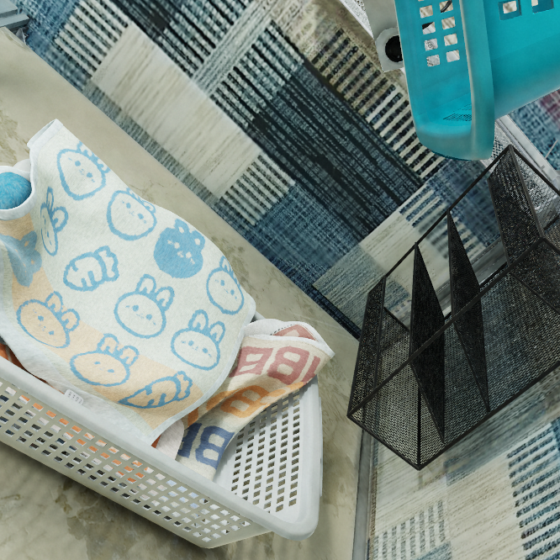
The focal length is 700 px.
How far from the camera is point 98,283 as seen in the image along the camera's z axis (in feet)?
2.142

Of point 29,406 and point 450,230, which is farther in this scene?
point 450,230

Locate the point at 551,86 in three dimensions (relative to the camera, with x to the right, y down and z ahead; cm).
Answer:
(11.4, -8.1, 30.6)

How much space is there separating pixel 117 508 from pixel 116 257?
9.05 inches

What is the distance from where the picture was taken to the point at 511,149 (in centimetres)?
93.0

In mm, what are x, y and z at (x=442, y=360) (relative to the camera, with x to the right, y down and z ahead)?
(224, 111, 953)

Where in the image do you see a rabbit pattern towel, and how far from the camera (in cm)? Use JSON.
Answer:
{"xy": [122, 306], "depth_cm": 65.3}

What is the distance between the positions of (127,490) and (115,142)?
595mm

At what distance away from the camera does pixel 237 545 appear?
0.641 meters

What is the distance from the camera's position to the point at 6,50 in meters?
0.983

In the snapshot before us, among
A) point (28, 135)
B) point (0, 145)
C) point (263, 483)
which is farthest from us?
point (28, 135)

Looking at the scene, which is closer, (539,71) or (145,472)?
(539,71)

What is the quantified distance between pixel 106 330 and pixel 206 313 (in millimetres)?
103

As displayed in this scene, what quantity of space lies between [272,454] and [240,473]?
37 millimetres

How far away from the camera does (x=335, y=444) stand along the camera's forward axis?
884 mm

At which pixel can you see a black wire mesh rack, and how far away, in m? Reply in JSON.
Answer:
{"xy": [464, 309], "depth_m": 0.718}

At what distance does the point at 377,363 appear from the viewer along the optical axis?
33.24 inches

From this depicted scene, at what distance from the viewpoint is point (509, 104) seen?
0.997 feet

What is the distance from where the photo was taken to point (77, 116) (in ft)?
3.266
